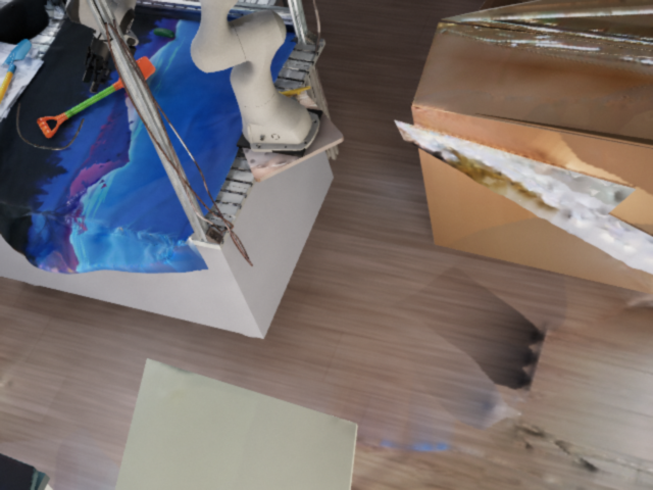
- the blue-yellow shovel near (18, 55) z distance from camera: 11 ft
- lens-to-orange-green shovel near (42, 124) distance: 11 ft
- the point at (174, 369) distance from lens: 9 ft
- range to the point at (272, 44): 9 ft
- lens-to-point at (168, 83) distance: 11 ft
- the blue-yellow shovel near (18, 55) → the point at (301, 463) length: 6 ft
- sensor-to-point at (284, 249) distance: 11 ft
